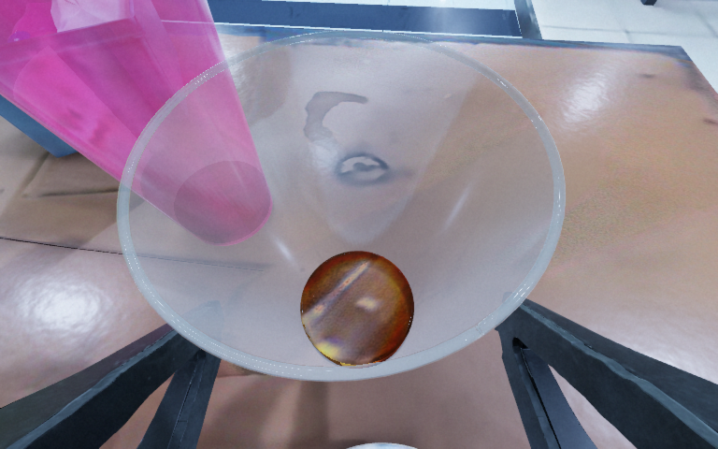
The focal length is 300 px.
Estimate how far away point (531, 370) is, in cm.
8.2
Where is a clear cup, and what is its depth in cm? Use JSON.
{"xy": [433, 206], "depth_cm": 11.4}
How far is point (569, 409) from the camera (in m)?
0.076
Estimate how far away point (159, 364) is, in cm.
6.7
